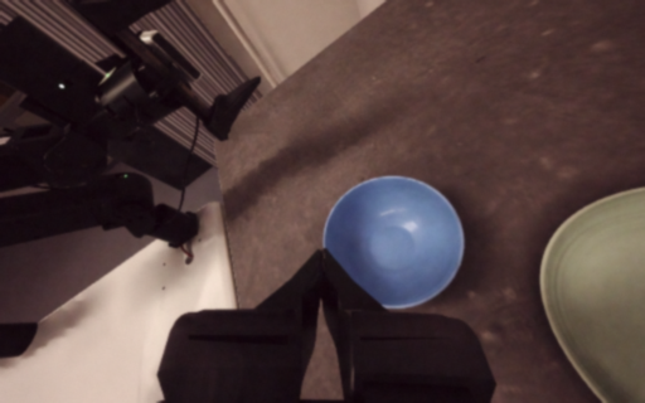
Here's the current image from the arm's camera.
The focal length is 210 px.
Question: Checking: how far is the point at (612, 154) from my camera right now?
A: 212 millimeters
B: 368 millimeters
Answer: A: 212 millimeters

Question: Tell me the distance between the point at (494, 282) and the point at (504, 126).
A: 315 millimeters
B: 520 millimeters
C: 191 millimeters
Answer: C: 191 millimeters

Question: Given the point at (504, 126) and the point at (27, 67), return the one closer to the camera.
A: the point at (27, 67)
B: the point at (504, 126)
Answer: A: the point at (27, 67)

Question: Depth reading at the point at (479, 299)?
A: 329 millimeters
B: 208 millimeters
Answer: B: 208 millimeters

